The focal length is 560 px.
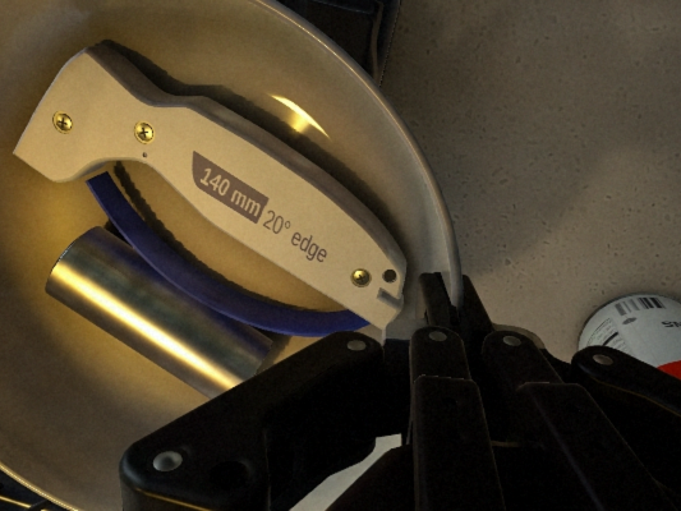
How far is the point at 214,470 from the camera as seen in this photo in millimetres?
86

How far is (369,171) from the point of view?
197 millimetres

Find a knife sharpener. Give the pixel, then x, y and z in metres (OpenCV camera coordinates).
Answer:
(341,229), at (0.000, -0.009, 0.188)

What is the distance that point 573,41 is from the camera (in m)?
0.31

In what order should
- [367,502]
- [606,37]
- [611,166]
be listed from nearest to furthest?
[367,502], [606,37], [611,166]

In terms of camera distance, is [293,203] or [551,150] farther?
[551,150]

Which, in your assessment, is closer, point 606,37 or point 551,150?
point 606,37

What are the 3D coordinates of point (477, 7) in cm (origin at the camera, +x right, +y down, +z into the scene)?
(7.5, -13.6, 30.7)

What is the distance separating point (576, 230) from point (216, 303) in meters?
0.23

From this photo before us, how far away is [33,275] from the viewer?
0.22 metres

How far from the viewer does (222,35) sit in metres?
0.18

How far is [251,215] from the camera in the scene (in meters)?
0.19

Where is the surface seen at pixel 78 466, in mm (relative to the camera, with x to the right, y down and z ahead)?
(-94, 76, 204)

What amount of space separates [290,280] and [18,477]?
0.374 ft

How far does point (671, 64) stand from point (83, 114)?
0.29 metres

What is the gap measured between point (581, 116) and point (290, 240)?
21.2cm

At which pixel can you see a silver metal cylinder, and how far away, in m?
(156, 304), 0.201 m

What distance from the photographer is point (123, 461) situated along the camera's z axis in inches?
3.38

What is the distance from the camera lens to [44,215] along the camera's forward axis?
22.0 cm
